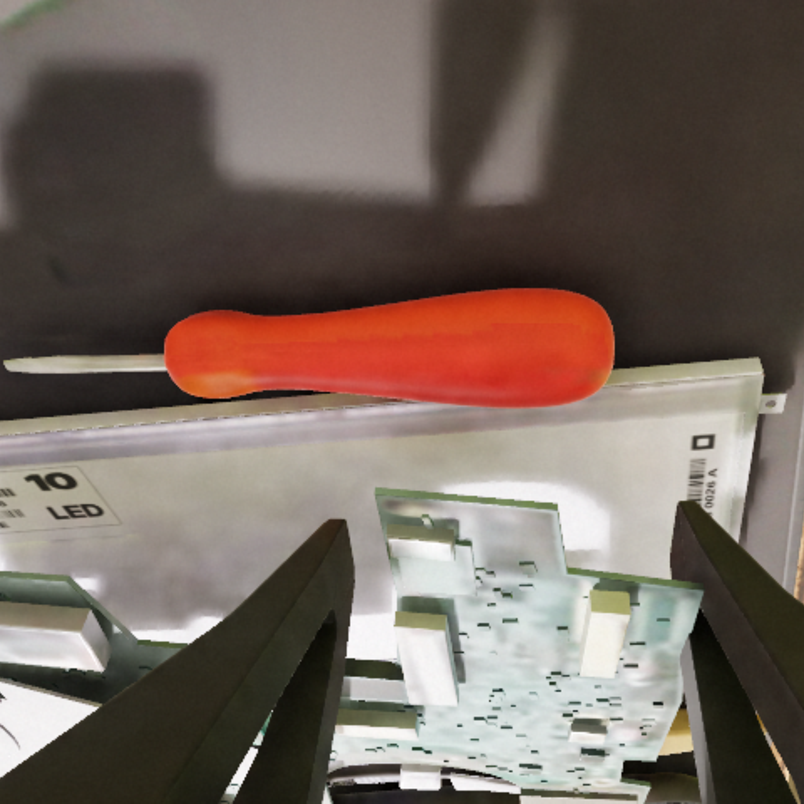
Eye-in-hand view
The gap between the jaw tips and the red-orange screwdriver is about 30 millimetres.
